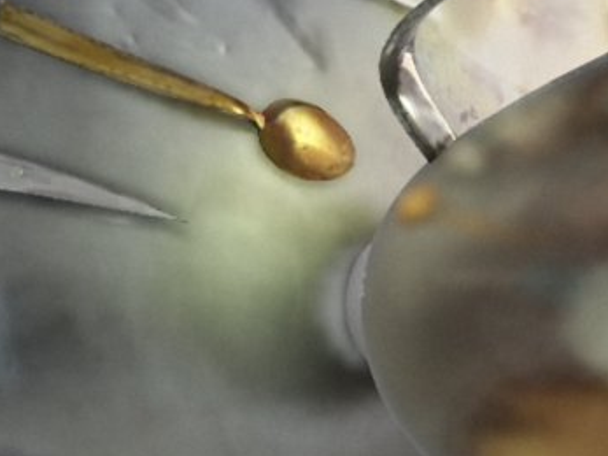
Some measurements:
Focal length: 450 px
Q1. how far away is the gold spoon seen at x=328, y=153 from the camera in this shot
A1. 29.1 cm

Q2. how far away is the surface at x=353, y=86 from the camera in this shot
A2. 31.2 cm

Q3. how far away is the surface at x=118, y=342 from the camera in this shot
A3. 20.9 cm

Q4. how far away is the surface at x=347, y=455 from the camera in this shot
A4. 27.7 cm

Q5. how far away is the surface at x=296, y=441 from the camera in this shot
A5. 25.8 cm

